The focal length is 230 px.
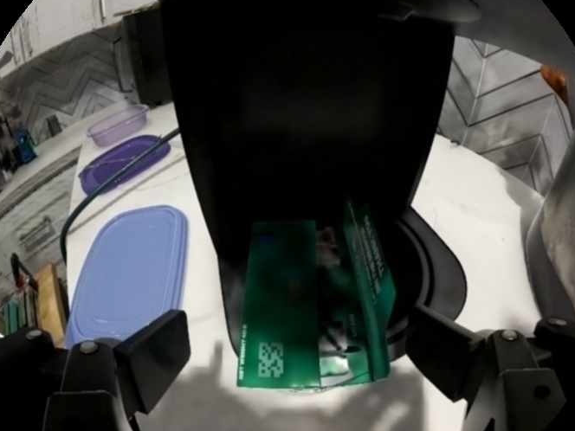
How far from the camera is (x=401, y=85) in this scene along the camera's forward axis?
0.368 ft

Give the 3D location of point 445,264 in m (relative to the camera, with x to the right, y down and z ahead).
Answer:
(0.098, 0.030, 0.118)

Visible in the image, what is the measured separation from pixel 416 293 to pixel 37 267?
104.0cm

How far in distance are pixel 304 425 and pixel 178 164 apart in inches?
12.97

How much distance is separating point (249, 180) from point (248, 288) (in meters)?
0.065

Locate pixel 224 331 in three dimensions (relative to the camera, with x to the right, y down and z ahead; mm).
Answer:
(-42, 77, 136)

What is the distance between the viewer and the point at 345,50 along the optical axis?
10.2 cm

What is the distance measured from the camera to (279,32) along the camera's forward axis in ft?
0.288

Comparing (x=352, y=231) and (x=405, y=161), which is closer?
(x=352, y=231)

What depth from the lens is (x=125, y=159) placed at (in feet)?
1.044

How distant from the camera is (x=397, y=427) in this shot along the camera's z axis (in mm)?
82

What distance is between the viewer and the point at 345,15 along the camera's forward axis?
3.43 inches

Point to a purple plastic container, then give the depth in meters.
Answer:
[101,133], 0.356 meters

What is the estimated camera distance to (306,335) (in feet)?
0.278

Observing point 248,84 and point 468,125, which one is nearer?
point 248,84

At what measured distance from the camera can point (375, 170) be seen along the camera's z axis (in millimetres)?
158

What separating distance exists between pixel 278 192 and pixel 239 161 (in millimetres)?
40

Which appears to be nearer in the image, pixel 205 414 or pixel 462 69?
pixel 205 414
